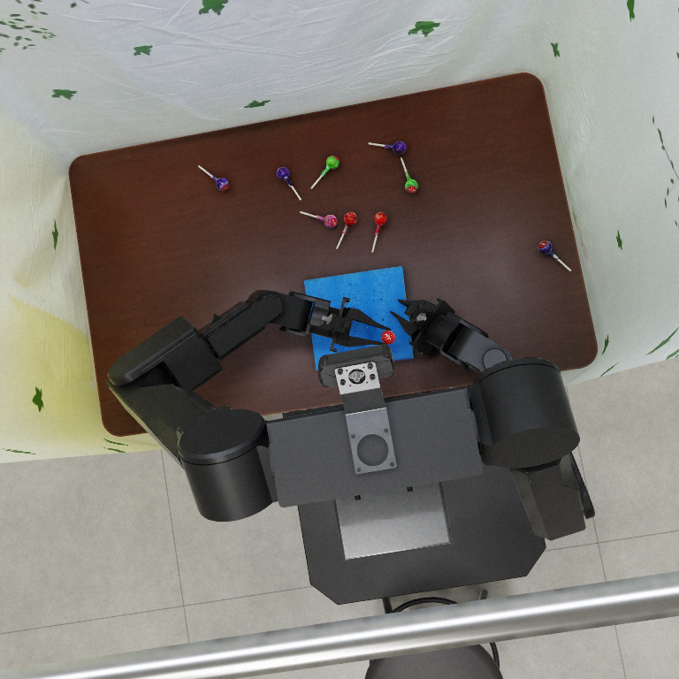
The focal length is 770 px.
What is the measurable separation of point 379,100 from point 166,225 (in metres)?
0.506

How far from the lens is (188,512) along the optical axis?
2.288 metres

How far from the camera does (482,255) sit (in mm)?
1516

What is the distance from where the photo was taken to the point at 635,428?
2.162 meters

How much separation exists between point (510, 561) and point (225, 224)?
3.584ft

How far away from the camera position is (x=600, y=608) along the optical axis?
1.124 feet

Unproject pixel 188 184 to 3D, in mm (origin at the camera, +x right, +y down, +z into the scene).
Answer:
(-312, -321, 1601)

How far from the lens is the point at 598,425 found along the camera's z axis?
2.175m

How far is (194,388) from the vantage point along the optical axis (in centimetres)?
135.8

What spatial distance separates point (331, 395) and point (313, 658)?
1.171 meters

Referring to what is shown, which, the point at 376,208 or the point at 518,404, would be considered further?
the point at 376,208

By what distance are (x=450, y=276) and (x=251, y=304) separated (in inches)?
15.81

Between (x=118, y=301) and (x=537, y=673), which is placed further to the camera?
(x=537, y=673)

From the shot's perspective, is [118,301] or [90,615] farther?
[90,615]

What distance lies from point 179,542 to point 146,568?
0.416 ft

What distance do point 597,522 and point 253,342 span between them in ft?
3.888

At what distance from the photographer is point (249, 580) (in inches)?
88.52

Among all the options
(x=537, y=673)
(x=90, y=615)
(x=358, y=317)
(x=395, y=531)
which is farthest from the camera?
(x=90, y=615)

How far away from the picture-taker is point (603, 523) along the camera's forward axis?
2149 millimetres

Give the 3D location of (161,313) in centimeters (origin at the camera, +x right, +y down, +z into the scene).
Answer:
(-36.5, -5.3, 158.2)

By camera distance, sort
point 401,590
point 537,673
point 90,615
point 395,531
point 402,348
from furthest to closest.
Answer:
point 90,615, point 537,673, point 401,590, point 402,348, point 395,531

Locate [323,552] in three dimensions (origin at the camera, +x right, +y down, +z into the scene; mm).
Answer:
(-42, 548, 1993)

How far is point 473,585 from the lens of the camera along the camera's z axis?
217.4 centimetres
